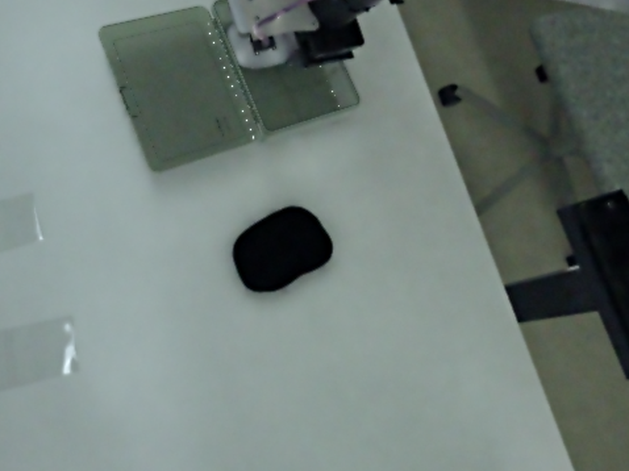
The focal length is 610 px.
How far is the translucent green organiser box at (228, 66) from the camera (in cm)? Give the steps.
Actual span ≈ 16.1 cm
Edge pixels: (211, 6), (250, 144)
Span in the image = √((250 - 211)² + (144 - 6)²) = 143 px
Depth = focal length · actual span / span in the image = 610 · 16.1 / 143 = 68.7 cm
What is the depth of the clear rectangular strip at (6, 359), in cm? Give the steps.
Actual span ≈ 5.1 cm
Edge pixels: (0, 330), (13, 387)
Span in the image = √((13 - 0)² + (387 - 330)²) = 58 px
Depth = focal length · actual span / span in the image = 610 · 5.1 / 58 = 53.6 cm
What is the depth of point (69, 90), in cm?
64.0
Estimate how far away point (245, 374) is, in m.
0.597
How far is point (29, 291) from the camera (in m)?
0.566
